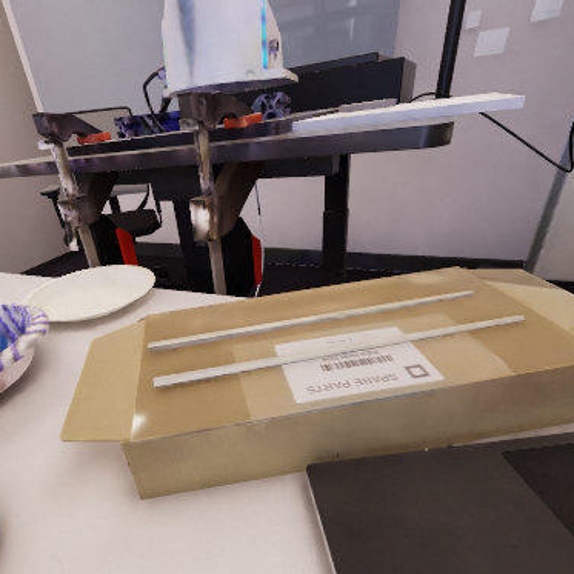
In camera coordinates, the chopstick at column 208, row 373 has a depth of 186 mm.
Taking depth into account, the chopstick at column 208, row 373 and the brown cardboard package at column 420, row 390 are 107 mm apart.
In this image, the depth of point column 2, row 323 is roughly 296 mm.
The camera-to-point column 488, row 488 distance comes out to 170 mm.
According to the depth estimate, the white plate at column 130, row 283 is 430 mm from the camera.
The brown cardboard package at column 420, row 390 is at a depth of 184 mm.
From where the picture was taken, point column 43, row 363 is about 278 mm away.
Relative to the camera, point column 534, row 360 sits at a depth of 206 mm.
